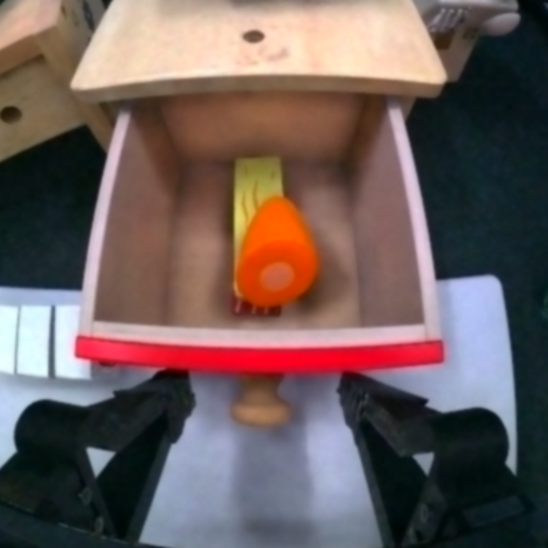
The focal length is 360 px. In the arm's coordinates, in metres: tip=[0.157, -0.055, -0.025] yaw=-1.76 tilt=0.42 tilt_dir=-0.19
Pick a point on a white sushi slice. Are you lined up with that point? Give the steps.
White sushi slice: at (40, 329)
Where the gripper would land: (267, 380)
Offset right in the picture ~ -0.111 m
Offset up in the picture ~ 0.016 m
Picture right, in the arm's axes = (cos(yaw), sin(yaw)) = (cos(-1.76), sin(-1.76)) = (-0.188, -0.982)
Picture up, in the arm's axes = (-sin(yaw), cos(yaw)) = (0.982, -0.188)
Move = offset right * picture right + offset up * picture up = -0.111 * (-0.188, -0.982) + 0.016 * (0.982, -0.188) = (0.037, 0.106) m
New position = tip + move = (0.157, -0.055) + (0.037, 0.106) = (0.194, 0.051) m
Length of the move = sqrt(0.037**2 + 0.106**2) = 0.112 m
Lined up (within 0.02 m)? 0.112 >= 0.02, so no
